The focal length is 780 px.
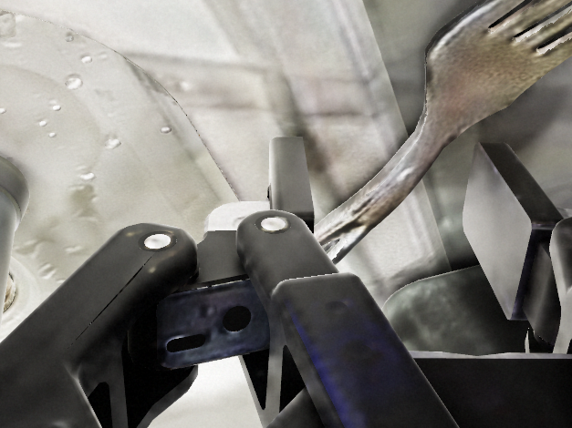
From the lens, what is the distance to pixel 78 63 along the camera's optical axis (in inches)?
12.09

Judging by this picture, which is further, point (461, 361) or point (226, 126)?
point (226, 126)

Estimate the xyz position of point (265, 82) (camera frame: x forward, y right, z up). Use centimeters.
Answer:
(15.6, -0.4, 2.7)

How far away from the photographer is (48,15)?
0.141m

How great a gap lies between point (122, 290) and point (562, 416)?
0.058 metres

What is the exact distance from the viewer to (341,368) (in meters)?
0.089

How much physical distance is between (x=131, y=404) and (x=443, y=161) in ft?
0.323

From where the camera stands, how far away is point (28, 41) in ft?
0.974

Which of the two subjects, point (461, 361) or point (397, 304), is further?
point (397, 304)

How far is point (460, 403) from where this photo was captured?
0.094 meters

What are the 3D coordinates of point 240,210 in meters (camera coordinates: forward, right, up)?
(0.140, -0.008, 0.001)

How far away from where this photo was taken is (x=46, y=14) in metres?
0.141

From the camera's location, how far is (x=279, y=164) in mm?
151

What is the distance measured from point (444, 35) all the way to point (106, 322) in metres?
0.088

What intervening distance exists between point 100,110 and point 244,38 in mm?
195

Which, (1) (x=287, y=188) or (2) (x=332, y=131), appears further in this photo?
(2) (x=332, y=131)

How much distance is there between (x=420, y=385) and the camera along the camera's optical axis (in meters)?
0.087
